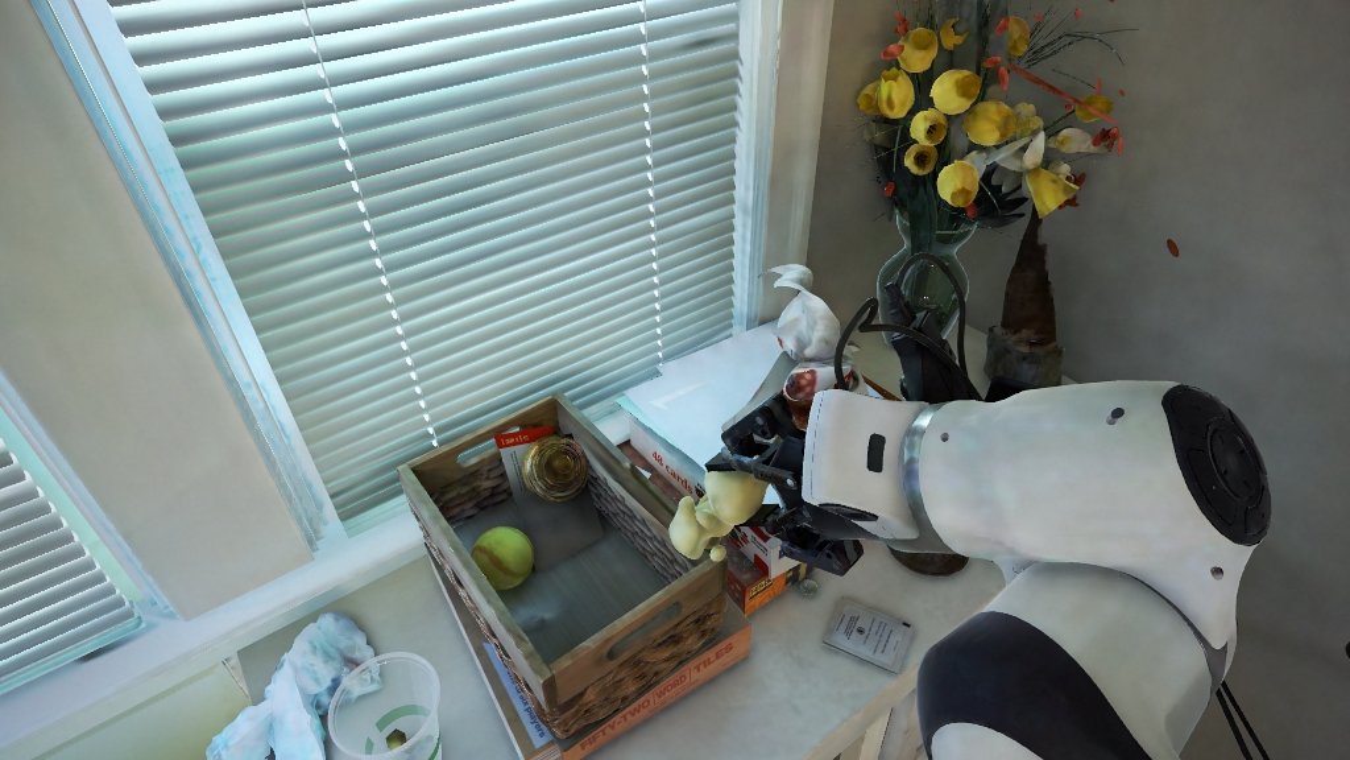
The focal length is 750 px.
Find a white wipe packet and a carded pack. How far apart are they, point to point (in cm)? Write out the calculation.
White wipe packet: pixel (882, 632), depth ~ 79.7 cm
Carded pack: pixel (554, 508), depth ~ 80.9 cm
Offset across the image ~ 37.6 cm
Depth offset = 80.9 - 79.7 = 1.2 cm
Distance = sqrt(offset across the image**2 + depth offset**2) = sqrt(37.6**2 + 1.2**2) = 37.6 cm
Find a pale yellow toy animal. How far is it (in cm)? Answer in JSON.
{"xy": [690, 535], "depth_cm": 59.1}
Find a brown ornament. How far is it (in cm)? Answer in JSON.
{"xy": [1028, 337], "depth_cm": 104.9}
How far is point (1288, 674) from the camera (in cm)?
103.2
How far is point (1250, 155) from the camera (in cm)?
83.7
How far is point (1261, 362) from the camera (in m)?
0.91
